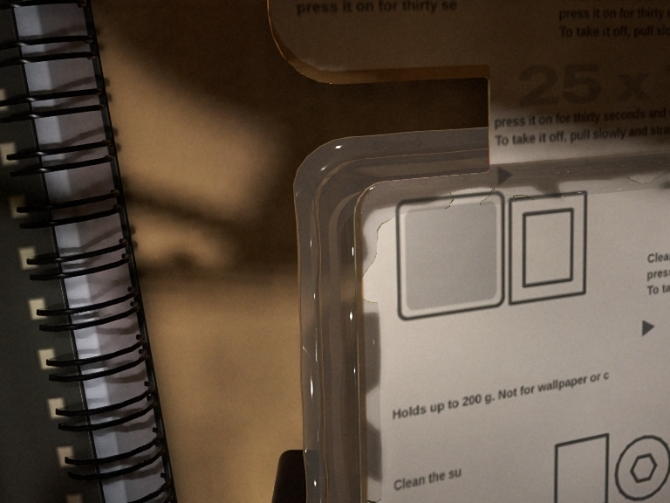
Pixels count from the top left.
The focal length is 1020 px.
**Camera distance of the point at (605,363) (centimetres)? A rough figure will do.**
14cm

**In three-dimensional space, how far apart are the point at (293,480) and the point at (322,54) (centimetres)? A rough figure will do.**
6cm

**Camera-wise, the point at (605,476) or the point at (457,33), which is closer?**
the point at (457,33)

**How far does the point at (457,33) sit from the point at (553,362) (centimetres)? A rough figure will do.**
5cm

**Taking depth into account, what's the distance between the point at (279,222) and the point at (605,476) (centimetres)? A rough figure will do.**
7cm

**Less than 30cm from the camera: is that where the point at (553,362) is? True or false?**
true

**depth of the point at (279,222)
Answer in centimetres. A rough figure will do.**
17cm

